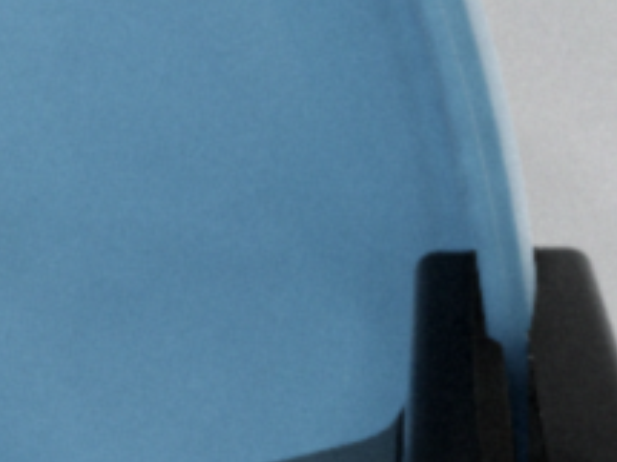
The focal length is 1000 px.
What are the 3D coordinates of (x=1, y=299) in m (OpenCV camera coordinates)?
(-0.046, 0.010, 0.160)

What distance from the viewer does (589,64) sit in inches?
9.80

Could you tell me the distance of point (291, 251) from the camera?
0.377 ft

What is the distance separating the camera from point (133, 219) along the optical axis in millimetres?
131

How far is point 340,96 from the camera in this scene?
0.103 m

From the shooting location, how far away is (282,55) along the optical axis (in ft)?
0.348

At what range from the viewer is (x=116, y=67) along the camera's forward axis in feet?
0.405

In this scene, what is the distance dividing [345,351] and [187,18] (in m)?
0.041

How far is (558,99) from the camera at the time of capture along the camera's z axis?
25.5 centimetres

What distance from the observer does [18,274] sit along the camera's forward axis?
0.154m

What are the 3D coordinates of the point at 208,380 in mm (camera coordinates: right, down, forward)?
(-13, 19, 133)

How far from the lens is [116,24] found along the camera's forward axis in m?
0.121

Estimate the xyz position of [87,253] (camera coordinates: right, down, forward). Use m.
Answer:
(-0.029, 0.003, 0.140)
